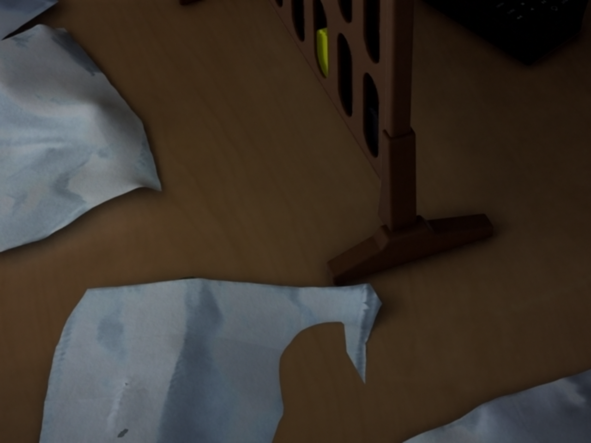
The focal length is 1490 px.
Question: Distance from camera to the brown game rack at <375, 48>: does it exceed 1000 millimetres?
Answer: no

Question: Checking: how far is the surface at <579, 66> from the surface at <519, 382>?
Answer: around 245 millimetres

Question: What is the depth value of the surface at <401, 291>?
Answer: around 776 millimetres

